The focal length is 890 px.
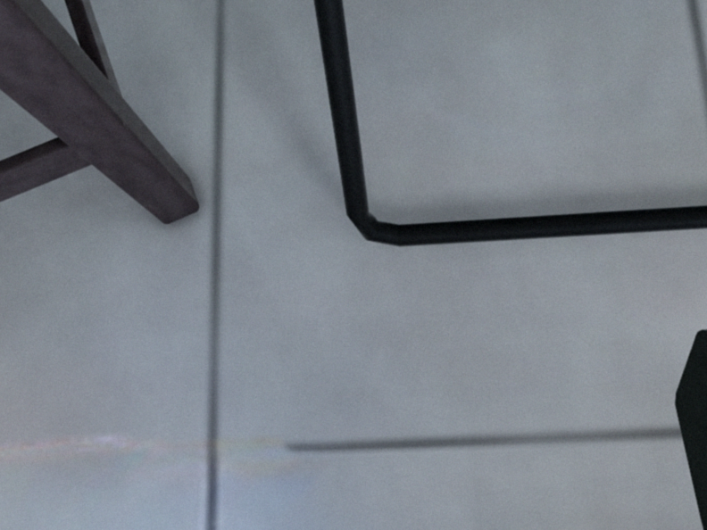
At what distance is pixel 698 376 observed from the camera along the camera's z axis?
120 millimetres

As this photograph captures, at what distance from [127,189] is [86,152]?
0.063m

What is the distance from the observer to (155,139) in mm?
671

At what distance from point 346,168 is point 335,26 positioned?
0.118 meters

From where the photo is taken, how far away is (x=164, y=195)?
2.255ft

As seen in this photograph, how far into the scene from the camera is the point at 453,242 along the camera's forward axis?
691 millimetres

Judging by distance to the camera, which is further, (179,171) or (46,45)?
(179,171)

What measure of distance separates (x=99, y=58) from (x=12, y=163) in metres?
0.095

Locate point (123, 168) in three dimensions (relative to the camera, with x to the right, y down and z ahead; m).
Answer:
(-0.166, -0.070, 0.635)

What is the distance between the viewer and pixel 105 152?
0.611m

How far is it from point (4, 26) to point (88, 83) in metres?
0.079

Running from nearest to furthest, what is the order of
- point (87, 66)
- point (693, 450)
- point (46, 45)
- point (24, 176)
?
1. point (693, 450)
2. point (46, 45)
3. point (87, 66)
4. point (24, 176)

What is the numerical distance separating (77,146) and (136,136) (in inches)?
1.66

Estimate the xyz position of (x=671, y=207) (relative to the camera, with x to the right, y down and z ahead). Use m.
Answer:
(0.240, -0.044, 0.681)

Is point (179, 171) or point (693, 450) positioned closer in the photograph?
point (693, 450)

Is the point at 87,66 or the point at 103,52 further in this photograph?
the point at 103,52

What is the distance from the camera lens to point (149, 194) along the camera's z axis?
0.678 meters

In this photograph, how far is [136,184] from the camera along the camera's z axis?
0.659m

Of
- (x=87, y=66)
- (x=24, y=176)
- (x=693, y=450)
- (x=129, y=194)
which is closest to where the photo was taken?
(x=693, y=450)

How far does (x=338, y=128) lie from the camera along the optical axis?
23.88 inches

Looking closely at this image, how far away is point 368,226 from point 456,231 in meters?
0.068

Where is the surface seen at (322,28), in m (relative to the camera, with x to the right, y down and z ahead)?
(-0.019, -0.146, 0.546)

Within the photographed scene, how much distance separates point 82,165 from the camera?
0.618m
